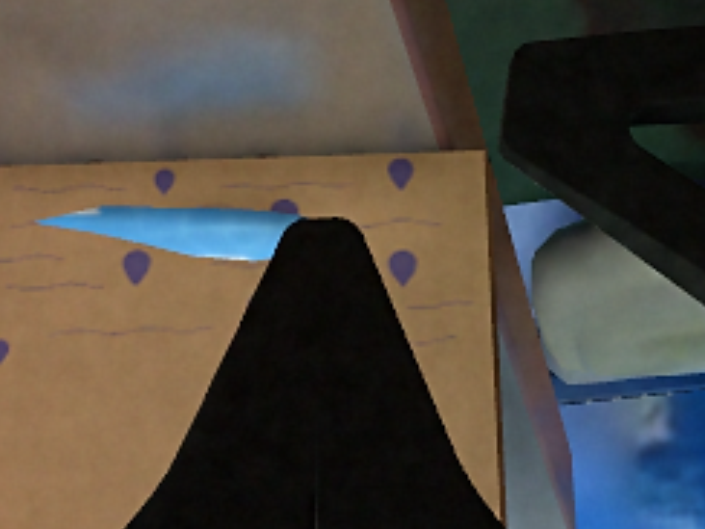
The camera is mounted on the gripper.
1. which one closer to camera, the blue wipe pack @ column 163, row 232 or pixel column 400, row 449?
It looks like pixel column 400, row 449 is nearer.
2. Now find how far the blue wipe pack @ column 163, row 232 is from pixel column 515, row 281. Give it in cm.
18.4 centimeters or so.
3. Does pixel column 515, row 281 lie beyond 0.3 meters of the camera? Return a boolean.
true
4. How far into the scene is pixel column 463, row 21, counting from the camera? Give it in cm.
Roughly 176.3 centimeters.
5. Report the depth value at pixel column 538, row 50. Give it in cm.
Looks like 20.5 centimeters.
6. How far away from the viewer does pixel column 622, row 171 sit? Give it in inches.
7.9 inches or so.
